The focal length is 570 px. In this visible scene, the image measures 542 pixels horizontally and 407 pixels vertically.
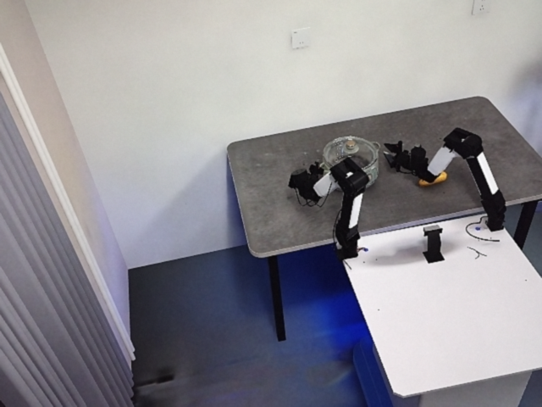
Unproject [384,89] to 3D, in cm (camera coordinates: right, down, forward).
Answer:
(56.8, -56.8, 283.1)

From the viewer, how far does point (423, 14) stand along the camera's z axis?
2.602 metres

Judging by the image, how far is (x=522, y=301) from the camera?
199.5 centimetres

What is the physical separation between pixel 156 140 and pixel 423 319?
150.9 cm

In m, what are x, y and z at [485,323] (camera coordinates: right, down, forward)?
(0.732, 0.409, 1.938)

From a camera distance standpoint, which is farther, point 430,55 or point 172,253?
point 172,253

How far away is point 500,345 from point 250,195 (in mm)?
1194

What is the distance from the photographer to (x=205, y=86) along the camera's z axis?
102.81 inches

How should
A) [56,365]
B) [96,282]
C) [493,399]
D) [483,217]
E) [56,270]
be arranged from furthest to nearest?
1. [96,282]
2. [483,217]
3. [493,399]
4. [56,270]
5. [56,365]

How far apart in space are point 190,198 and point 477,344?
1678 millimetres

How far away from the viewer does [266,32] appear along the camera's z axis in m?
2.497

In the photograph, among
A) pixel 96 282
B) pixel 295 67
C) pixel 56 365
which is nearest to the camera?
pixel 56 365

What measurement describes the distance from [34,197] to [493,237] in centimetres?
169.1

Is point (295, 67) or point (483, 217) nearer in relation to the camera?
point (483, 217)

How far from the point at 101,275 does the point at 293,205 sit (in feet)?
2.921

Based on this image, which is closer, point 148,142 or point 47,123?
point 47,123

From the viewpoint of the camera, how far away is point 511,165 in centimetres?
255.2

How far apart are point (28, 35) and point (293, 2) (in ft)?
3.531

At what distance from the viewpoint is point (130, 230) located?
3096 mm

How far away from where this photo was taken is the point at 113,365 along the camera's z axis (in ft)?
8.069

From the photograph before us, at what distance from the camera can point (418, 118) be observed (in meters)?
2.868

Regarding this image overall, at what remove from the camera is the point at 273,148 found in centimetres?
278.0

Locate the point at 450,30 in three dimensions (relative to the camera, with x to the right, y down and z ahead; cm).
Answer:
(85.1, -81.5, 268.8)
